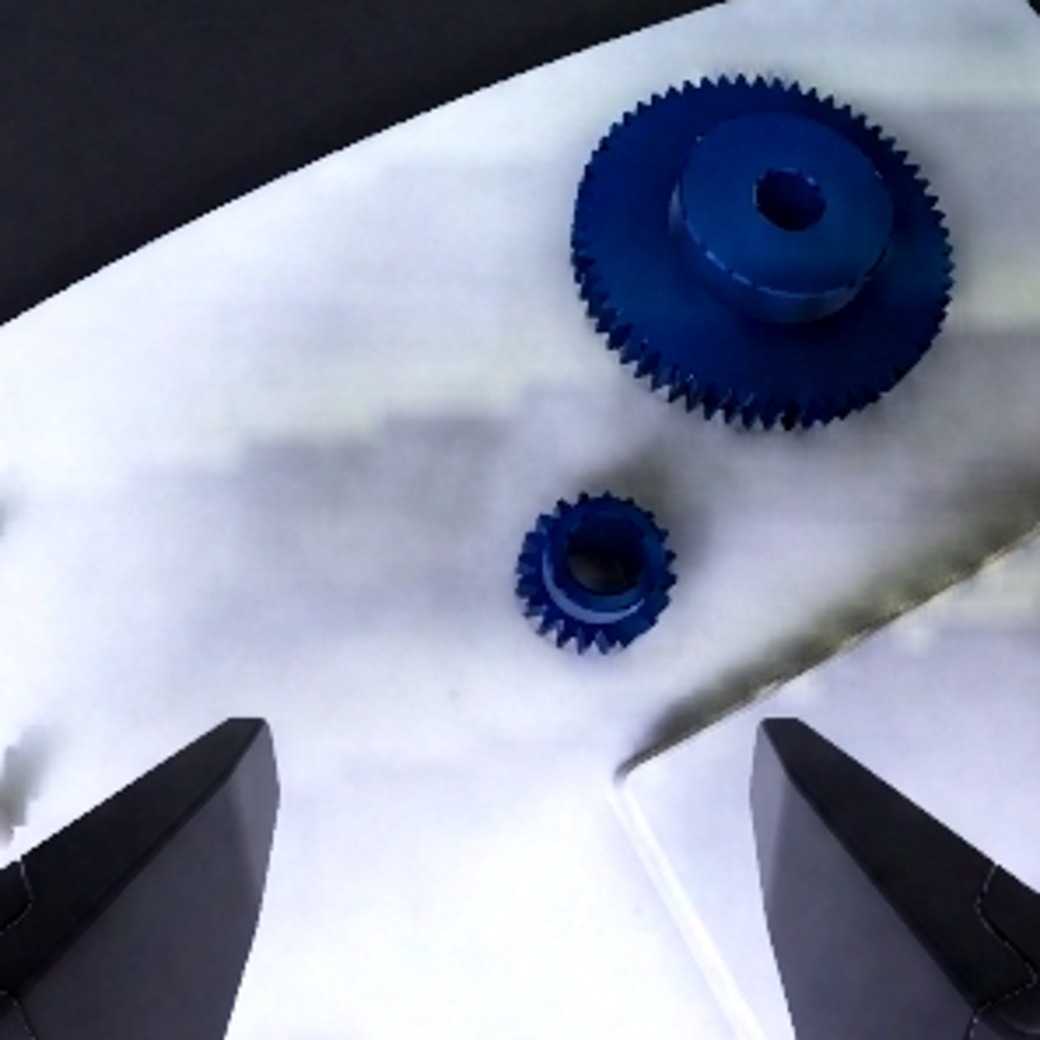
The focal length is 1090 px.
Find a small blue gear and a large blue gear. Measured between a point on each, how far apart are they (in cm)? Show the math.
Small blue gear: pixel (632, 544), depth ~ 15.0 cm
Large blue gear: pixel (709, 260), depth ~ 15.0 cm
Gap across the image ~ 4.3 cm
Depth gap = 15.0 - 15.0 = 0.0 cm
Distance = sqrt(gap across the image**2 + depth gap**2) = sqrt(4.3**2 + 0.0**2) = 4.3 cm
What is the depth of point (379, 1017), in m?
0.15
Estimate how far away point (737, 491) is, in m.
0.17
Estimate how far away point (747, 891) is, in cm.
14.4
